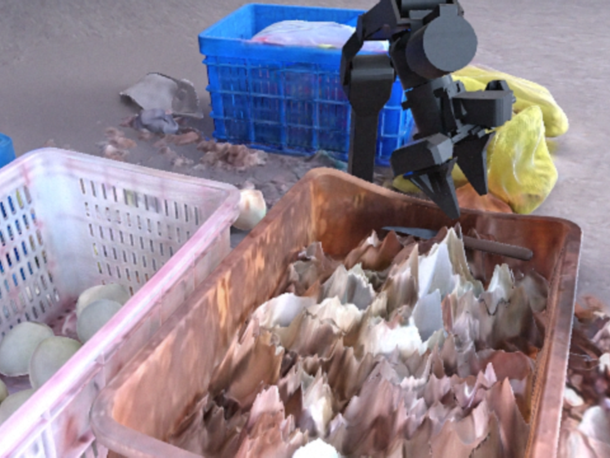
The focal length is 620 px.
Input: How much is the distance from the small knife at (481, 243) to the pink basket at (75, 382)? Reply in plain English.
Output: The real-world distance between the small knife at (481, 243) and the pink basket at (75, 382) is approximately 507 mm.
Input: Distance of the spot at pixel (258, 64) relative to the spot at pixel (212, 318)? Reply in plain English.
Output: The segment joining the spot at pixel (212, 318) and the spot at pixel (258, 64) has a length of 945 mm.
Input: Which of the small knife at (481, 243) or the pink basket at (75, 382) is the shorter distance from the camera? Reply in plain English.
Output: Between the small knife at (481, 243) and the pink basket at (75, 382), the lens is nearest to the pink basket.
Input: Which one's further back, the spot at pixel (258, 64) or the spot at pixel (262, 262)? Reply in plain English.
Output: Of the pair the spot at pixel (258, 64) and the spot at pixel (262, 262), the one farther out is the spot at pixel (258, 64).
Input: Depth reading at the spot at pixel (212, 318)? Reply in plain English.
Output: The distance between the camera and the spot at pixel (212, 318) comes out to 688 mm.
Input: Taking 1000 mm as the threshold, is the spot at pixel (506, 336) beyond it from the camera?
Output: no
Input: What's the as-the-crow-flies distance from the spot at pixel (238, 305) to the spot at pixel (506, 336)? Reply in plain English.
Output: The estimated distance from the spot at pixel (506, 336) to the spot at pixel (238, 305) is 309 mm.
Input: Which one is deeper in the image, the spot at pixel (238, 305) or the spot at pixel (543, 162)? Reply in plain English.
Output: Of the spot at pixel (543, 162) and the spot at pixel (238, 305), the one sitting further away is the spot at pixel (543, 162).
